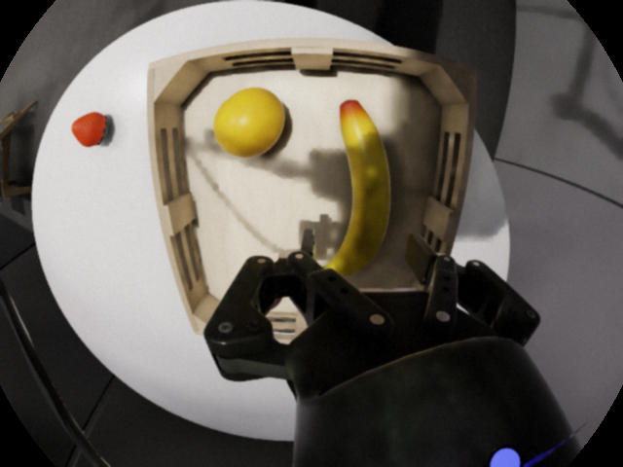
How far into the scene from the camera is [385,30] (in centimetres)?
68.9

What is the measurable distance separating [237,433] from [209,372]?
40.8cm

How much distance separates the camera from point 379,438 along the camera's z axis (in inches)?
1.11

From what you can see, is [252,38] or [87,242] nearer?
[252,38]

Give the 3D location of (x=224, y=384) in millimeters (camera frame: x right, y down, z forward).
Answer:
(-179, 310, 399)

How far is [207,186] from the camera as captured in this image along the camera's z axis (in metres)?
0.23

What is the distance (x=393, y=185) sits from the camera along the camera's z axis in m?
0.23

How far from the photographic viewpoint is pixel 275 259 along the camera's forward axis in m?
0.26

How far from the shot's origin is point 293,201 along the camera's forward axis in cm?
23.6

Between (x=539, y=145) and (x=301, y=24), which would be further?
(x=539, y=145)

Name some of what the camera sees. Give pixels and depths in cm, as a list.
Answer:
- yellow round fruit [242,133]: 15.8 cm
- red orange small fruit [90,128]: 16.7 cm
- yellow banana [363,222]: 20.7 cm

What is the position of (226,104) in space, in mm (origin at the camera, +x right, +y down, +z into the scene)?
(-66, -99, 158)

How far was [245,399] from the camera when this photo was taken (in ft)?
1.39

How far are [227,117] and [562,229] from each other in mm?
959

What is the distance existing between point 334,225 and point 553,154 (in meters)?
0.95

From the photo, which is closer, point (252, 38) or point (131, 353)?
point (252, 38)

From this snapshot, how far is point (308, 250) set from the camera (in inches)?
5.16

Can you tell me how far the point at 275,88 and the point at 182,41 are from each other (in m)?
0.13
